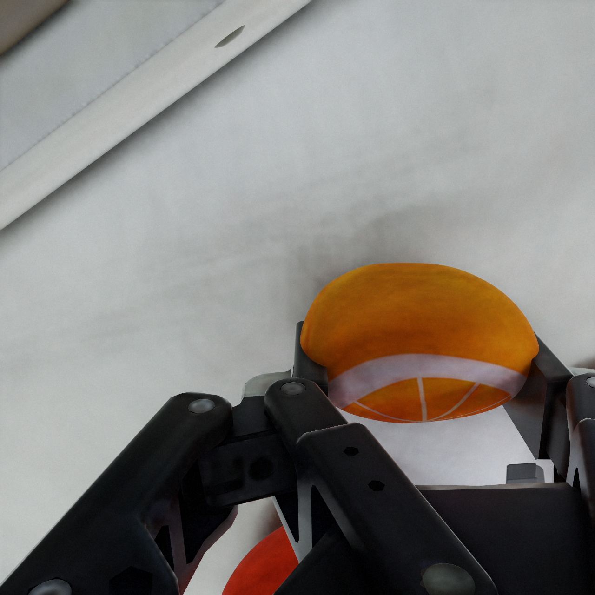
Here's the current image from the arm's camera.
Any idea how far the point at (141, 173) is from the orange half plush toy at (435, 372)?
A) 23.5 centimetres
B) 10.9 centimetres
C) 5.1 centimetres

B

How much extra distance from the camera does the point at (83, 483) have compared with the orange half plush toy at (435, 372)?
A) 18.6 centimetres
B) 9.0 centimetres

B

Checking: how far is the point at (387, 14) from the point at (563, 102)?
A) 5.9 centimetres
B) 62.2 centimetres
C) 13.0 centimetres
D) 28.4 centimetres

A

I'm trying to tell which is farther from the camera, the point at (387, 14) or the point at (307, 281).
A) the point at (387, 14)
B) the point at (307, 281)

B

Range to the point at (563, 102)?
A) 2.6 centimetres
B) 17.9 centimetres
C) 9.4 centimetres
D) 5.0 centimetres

B

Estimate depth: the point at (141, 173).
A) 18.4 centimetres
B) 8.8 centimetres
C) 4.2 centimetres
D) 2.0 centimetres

A

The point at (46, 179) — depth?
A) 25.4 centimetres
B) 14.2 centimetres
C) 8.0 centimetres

B

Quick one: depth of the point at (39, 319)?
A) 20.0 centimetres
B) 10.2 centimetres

A

